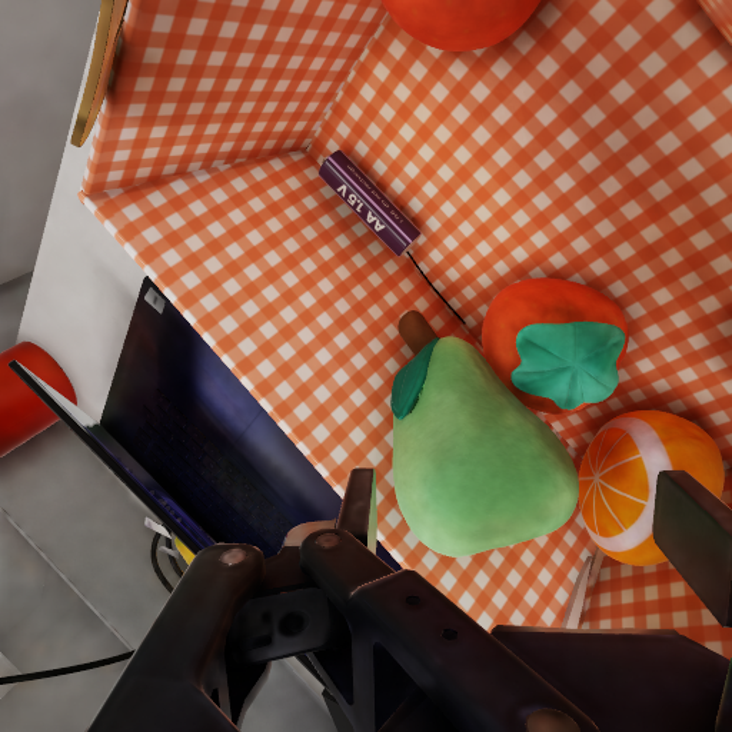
(1) Tell me the end-effector-frame translation to the red plush seen at column 579, row 326.
Solution: 2.8 centimeters to the right, 4.2 centimeters up and 3.6 centimeters forward.
(2) How far apart are the fingertips and the light green plush fruit seen at column 446, row 496?
Solution: ~2.1 centimeters.
(3) The battery seen at column 359, row 196, left of the hand or right of it?
Solution: Left.
(4) Side offset from my fingertips to the surface at column 157, row 453?
Solution: 24.2 centimeters to the left.
(5) If we only count the gripper's forward direction, how far is the battery seen at column 359, row 196 from the fingertips?
Solution: ~8.1 centimeters.
